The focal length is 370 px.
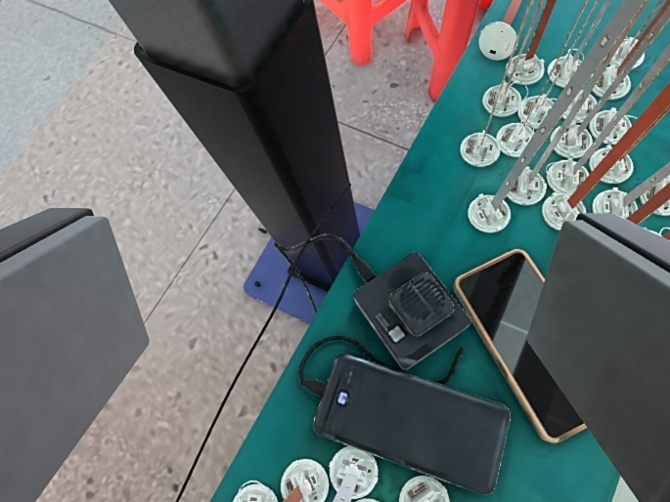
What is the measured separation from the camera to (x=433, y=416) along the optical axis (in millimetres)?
291

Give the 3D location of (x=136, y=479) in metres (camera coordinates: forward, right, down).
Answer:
(1.005, -0.552, 0.648)

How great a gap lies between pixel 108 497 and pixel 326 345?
108.1cm

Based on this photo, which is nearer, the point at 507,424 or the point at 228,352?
the point at 507,424

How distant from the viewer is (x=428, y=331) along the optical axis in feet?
1.017

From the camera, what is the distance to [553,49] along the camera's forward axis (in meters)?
0.445

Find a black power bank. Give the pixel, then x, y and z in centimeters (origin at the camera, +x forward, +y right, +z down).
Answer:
(424, 428), at (28.8, 7.7, 15.1)

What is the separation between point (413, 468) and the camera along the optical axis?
0.279 metres

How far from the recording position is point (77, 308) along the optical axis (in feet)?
0.185

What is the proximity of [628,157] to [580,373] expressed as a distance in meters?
0.426

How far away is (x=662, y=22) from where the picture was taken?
0.887 feet

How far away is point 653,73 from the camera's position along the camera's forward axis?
0.253 meters

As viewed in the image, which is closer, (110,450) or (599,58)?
(599,58)

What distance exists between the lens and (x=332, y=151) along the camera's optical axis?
67.4cm

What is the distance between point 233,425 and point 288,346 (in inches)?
10.57

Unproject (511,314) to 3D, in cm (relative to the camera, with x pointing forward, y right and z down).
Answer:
(32.1, 16.3, 6.1)

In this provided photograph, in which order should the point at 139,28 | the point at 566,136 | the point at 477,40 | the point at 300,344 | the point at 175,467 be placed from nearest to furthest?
the point at 300,344 < the point at 566,136 < the point at 139,28 < the point at 477,40 < the point at 175,467

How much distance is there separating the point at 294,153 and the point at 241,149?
0.246 feet
